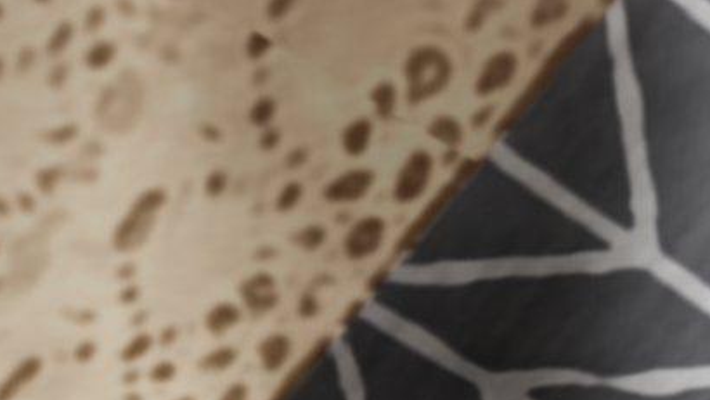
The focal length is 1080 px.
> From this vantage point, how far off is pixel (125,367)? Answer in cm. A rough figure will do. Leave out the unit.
14
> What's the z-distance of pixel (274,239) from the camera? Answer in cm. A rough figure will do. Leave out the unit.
14
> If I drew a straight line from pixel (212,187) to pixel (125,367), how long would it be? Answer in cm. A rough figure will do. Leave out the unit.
3
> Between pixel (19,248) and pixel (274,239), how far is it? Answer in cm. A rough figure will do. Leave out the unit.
3
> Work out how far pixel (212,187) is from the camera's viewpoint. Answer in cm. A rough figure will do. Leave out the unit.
13
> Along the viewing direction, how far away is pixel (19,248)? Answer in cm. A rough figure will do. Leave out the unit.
14
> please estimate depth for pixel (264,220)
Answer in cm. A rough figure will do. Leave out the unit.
13
